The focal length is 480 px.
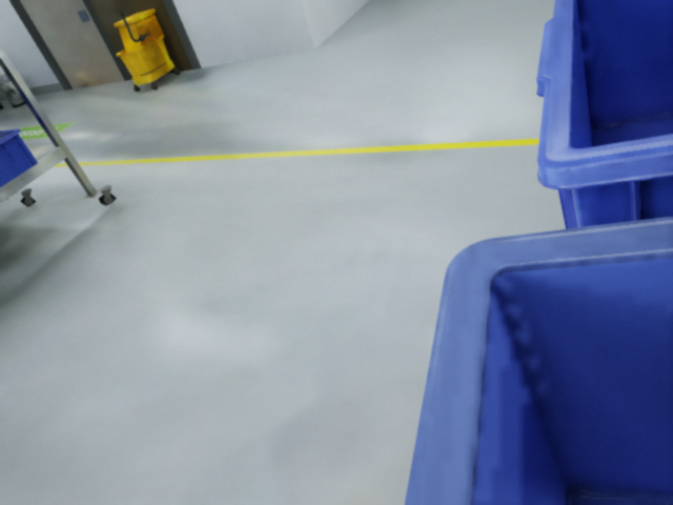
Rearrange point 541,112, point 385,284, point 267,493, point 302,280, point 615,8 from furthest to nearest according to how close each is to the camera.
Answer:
point 541,112
point 302,280
point 385,284
point 267,493
point 615,8

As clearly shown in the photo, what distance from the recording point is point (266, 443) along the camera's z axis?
126.3 centimetres

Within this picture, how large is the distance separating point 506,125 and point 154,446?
76.53 inches

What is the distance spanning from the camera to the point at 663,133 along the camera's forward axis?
20.10 inches

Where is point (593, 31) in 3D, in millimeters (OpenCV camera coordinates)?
(269, -232, 505)

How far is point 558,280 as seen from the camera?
15.8 cm

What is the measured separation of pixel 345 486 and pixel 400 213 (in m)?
1.090

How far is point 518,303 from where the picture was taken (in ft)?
0.557

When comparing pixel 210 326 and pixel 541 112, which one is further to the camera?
pixel 541 112

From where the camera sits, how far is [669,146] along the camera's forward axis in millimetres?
227

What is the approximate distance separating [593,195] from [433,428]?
0.644 feet

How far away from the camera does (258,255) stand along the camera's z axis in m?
1.955

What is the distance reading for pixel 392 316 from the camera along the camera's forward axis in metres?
1.498

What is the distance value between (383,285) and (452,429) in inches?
58.97

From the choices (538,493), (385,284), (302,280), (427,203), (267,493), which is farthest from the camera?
(427,203)

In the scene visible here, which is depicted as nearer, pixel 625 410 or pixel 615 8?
pixel 625 410

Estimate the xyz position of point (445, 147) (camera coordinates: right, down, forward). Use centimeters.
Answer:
(50.4, -48.4, 223.6)

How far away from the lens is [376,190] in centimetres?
209.9

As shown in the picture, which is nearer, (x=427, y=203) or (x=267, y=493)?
(x=267, y=493)

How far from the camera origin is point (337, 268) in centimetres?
175.2

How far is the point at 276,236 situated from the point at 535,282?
1.897m

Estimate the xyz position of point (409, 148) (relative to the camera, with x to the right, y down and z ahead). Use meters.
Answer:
(0.351, -0.498, 2.320)

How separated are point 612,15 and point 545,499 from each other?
49.2 cm
